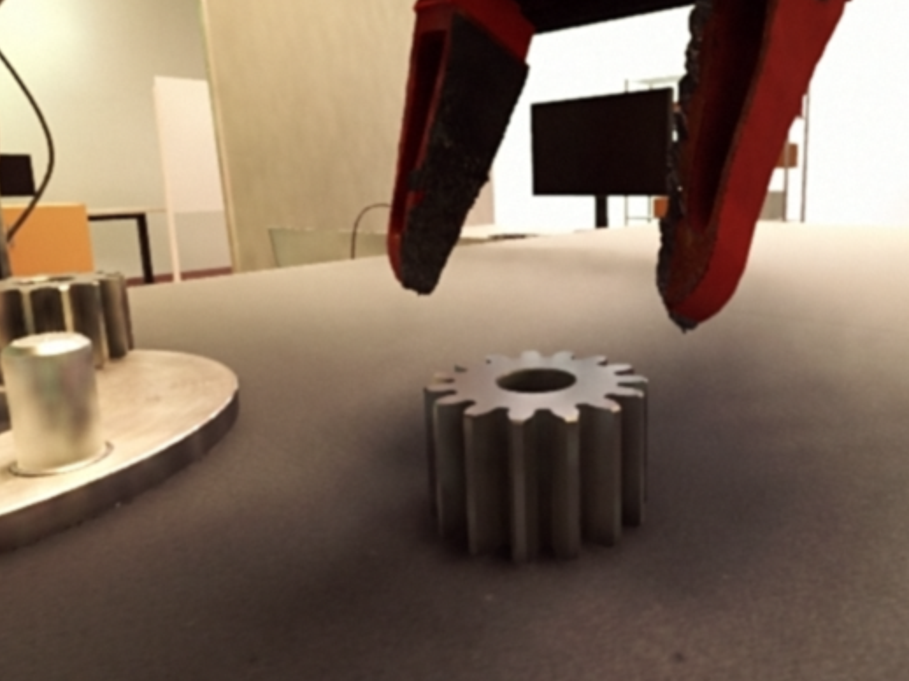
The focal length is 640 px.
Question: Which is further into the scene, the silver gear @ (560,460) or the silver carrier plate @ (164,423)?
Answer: silver carrier plate

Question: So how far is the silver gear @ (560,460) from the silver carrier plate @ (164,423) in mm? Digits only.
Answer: 103

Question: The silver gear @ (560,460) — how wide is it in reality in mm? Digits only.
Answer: 41

